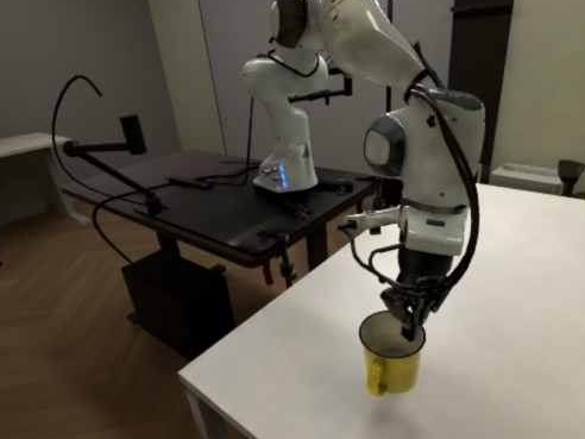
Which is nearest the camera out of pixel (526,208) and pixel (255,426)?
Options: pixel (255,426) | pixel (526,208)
pixel (255,426)
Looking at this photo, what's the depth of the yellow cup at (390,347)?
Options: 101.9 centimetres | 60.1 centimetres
60.1 centimetres
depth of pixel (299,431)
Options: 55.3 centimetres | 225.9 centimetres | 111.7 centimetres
55.3 centimetres
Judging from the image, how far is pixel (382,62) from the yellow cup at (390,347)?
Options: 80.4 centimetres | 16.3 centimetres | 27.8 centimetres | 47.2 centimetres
47.2 centimetres
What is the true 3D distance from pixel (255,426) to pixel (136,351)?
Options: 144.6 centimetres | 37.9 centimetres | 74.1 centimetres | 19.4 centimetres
144.6 centimetres
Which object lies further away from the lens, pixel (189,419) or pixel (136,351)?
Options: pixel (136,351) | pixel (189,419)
pixel (136,351)
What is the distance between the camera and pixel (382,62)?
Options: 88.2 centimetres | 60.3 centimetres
60.3 centimetres
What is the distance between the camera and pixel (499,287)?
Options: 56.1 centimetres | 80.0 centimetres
80.0 centimetres
